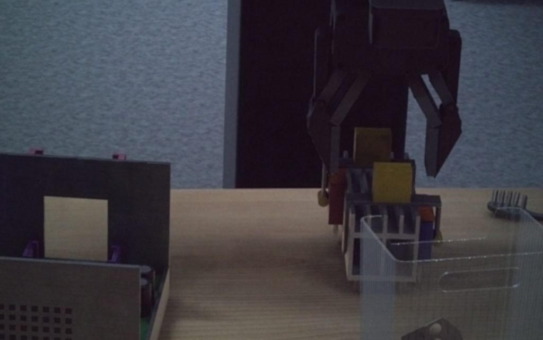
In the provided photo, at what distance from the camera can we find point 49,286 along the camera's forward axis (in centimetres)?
122.8

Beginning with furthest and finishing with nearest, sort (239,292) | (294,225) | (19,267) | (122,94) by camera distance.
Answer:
(122,94)
(294,225)
(239,292)
(19,267)

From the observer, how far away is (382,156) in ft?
4.76

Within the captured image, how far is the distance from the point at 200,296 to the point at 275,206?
161mm

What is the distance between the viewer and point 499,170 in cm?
309.1

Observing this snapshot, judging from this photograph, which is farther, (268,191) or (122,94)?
(122,94)

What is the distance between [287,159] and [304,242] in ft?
0.88

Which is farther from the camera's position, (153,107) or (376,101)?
(153,107)

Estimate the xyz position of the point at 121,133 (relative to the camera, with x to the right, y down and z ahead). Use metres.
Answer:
(-0.237, -0.057, 3.173)

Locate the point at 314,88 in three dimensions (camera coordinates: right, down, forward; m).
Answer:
(0.030, -0.057, 1.400)

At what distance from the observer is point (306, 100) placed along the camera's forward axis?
1.73m

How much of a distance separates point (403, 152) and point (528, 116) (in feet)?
5.14

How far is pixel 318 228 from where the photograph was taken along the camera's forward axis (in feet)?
4.96

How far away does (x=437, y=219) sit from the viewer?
1.41 m

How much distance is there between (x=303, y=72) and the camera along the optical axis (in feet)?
5.63

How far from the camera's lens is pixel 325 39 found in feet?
4.54

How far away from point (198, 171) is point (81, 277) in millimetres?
1828
